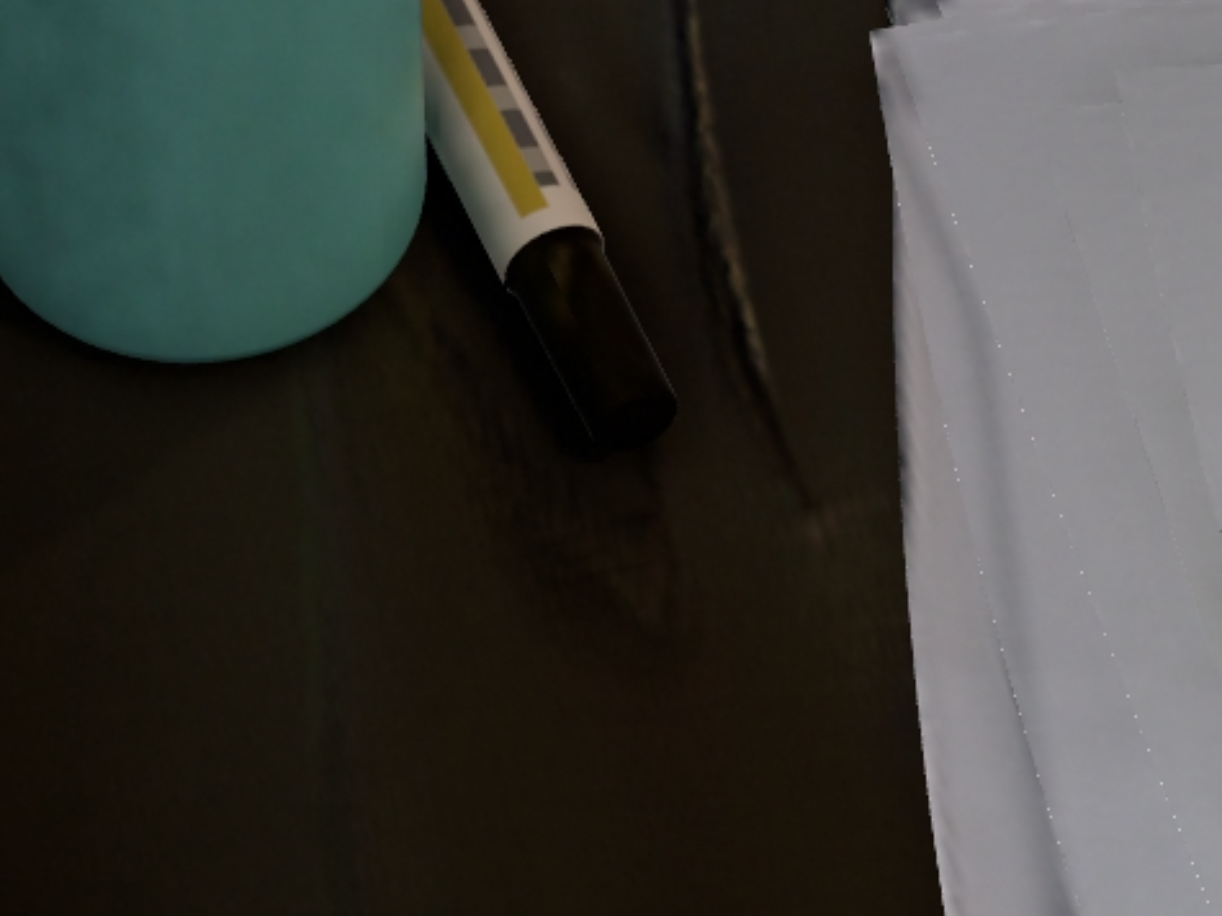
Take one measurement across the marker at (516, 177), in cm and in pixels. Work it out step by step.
Actual span ≈ 1.7 cm
Endpoints: (463, 205), (560, 154)
Apparent span = √((560 - 463)² + (205 - 154)²) = 110 px
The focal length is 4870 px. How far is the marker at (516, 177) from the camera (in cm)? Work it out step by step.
Distance from the camera = focal length × actual span / apparent span = 4870 × 1.7 / 110 = 75.3 cm
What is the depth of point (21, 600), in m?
0.702
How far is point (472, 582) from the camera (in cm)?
70.1
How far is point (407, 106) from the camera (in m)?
0.712
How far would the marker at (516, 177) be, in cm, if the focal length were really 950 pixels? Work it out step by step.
Distance from the camera = focal length × actual span / apparent span = 950 × 1.7 / 110 = 14.7 cm
